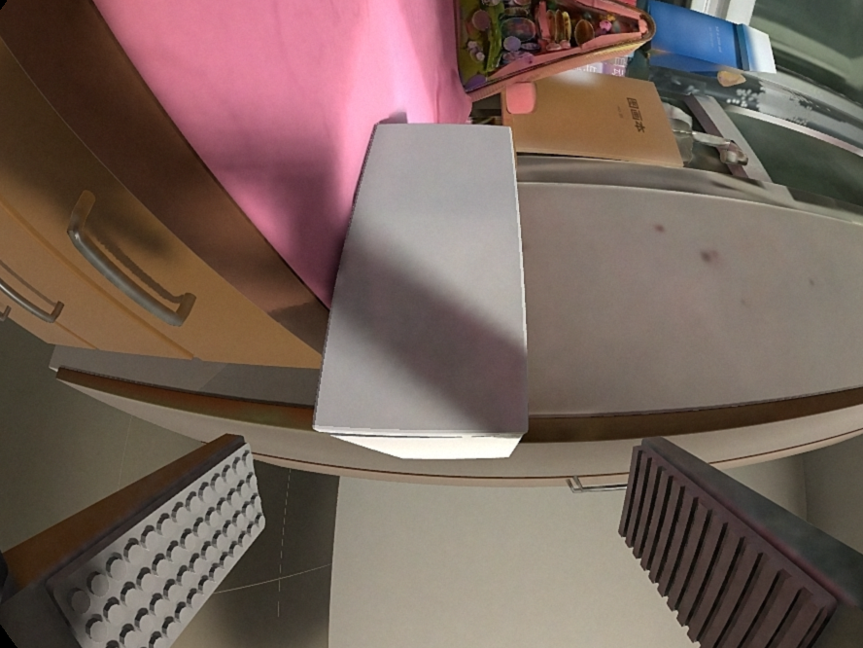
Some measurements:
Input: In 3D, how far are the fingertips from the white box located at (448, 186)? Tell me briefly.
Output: Estimated at 8.4cm.
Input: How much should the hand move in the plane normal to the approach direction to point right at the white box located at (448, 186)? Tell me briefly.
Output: It's 0.1cm right and 7.5cm up in the gripper's frame.
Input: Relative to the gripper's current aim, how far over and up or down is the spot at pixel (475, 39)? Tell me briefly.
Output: You'd go 2.7cm right and 32.6cm up.
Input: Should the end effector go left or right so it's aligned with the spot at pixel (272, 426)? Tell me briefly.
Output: The answer is left.
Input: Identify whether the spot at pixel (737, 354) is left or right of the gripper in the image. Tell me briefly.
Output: For the spot at pixel (737, 354), it's right.
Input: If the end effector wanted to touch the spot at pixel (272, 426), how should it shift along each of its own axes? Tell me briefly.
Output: It's 17.3cm left, 8.3cm down and 24.2cm forward.
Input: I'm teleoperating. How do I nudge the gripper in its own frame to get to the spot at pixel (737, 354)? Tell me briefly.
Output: It's 29.6cm right, 1.5cm down and 23.2cm forward.
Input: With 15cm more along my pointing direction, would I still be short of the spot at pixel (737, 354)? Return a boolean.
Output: true
